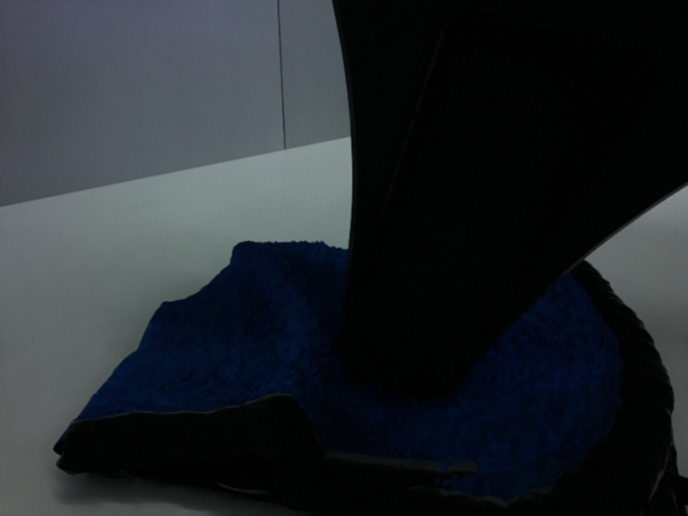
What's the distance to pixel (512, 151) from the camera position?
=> Approx. 6.4 cm.
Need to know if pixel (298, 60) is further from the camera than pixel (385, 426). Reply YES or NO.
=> YES.
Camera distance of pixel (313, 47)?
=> Approx. 52.9 cm.
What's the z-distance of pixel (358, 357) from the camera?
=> Approx. 8.5 cm.
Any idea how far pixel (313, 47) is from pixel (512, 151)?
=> Approx. 52.8 cm.
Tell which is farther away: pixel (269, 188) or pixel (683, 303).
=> Pixel (269, 188).
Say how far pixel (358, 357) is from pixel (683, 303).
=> Approx. 12.6 cm.
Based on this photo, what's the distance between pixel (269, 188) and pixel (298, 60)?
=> Approx. 27.6 cm.
